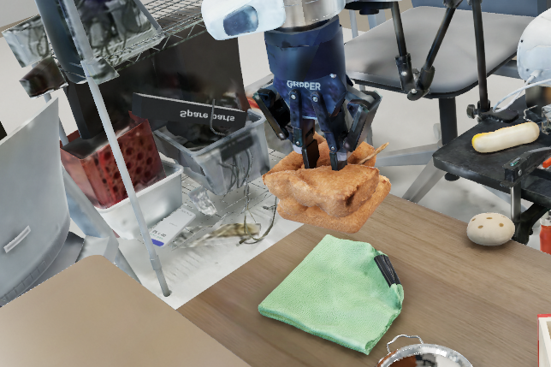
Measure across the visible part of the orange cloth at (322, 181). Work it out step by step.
Actual size ~ 13.6 cm
Edges: (266, 173), (390, 191)
Size in the image = sqrt((390 - 266)**2 + (191 - 173)**2) = 125 px
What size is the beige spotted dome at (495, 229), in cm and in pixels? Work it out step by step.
Actual size ~ 5.5 cm
Edges: (467, 229), (515, 229)
Size in the image = 515 - 467 = 48 px
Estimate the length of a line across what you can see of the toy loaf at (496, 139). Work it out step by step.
Actual size ~ 9.6 cm
Edges: (473, 145), (538, 130)
Size in the image = sqrt((538 - 473)**2 + (145 - 130)**2) = 67 px
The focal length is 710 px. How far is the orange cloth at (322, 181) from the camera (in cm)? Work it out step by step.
Depth = focal length * actual size / size in the image = 710 * 13.6 / 125 = 77.2 cm
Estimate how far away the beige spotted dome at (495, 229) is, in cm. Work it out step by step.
Depth = focal length * actual size / size in the image = 710 * 5.5 / 48 = 81.4 cm
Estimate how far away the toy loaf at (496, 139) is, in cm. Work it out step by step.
Depth = focal length * actual size / size in the image = 710 * 9.6 / 67 = 101.7 cm
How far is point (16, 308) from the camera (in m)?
0.705
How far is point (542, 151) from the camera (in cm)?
93.7
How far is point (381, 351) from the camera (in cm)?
74.2
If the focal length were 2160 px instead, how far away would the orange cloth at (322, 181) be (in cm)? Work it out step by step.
Depth = focal length * actual size / size in the image = 2160 * 13.6 / 125 = 235.0 cm
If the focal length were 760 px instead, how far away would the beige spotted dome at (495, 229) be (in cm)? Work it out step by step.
Depth = focal length * actual size / size in the image = 760 * 5.5 / 48 = 87.1 cm
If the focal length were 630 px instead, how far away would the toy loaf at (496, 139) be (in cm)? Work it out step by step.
Depth = focal length * actual size / size in the image = 630 * 9.6 / 67 = 90.3 cm
